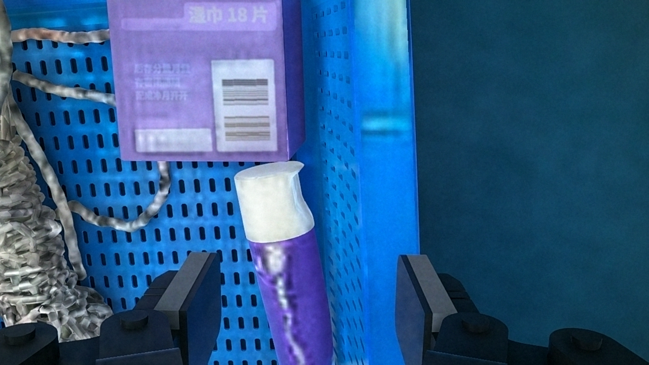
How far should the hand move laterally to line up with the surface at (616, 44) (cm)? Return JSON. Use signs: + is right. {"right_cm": 13.2}
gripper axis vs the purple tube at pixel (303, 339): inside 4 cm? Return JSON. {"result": false}
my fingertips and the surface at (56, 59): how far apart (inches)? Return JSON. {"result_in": 7.8}
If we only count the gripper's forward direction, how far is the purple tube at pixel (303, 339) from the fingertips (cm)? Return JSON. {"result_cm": 10.0}
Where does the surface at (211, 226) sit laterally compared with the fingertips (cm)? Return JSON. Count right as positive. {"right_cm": -4.9}
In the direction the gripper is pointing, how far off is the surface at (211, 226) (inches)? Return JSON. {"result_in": 5.5}
